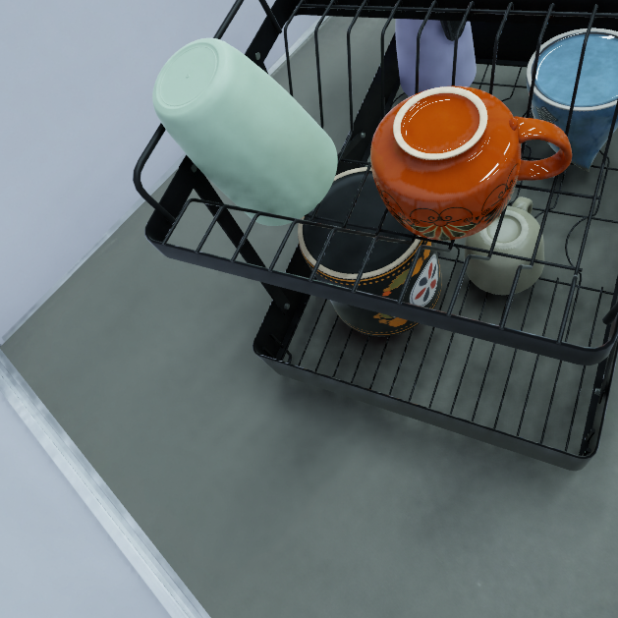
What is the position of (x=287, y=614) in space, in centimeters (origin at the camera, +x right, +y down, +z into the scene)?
(-1.7, 24.2, 44.7)

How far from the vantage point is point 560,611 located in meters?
0.393

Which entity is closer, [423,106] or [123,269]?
[423,106]

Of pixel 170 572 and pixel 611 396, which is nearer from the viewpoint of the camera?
pixel 611 396

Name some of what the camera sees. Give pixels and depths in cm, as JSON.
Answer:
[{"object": "orange cup", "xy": [461, 134], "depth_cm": 27.8}, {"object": "light green cup", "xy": [208, 120], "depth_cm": 28.7}, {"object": "black dish rack", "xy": [543, 19], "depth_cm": 31.3}]

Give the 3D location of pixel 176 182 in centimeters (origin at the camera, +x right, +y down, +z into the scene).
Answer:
(-7.9, -7.6, 33.0)

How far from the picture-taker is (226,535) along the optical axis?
48.8 cm

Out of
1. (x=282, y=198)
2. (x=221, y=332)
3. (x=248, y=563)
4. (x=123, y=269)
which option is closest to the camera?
(x=282, y=198)

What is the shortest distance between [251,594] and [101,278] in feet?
1.264

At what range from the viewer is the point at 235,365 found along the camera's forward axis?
21.85 inches

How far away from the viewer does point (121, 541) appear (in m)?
0.526

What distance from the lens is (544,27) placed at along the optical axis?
0.291 meters

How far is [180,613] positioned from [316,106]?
555 millimetres

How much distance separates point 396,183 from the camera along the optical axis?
11.37 inches

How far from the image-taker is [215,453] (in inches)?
20.57

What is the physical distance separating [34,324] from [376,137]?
513 mm

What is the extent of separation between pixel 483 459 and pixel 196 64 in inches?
14.21

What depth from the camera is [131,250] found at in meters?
0.662
